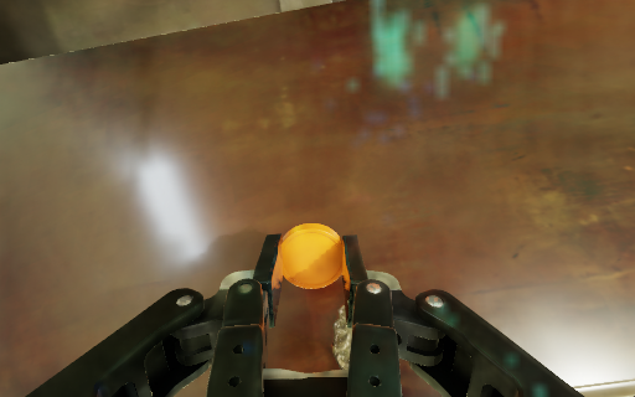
lens-to-orange disc at pixel [319, 264] distance	6.1 inches
direct distance the orange disc at pixel [319, 264]–the spot at [463, 37]	9.5 inches
the spot at [306, 103] ↔ the spot at [593, 189] distance	8.3 inches
range to the spot at [266, 211]	9.4 inches
sensor-to-spot at [357, 150] distance	9.9 inches
the spot at [463, 37] range from camera	11.1 inches
viewer distance to the spot at [411, 287]	8.3 inches
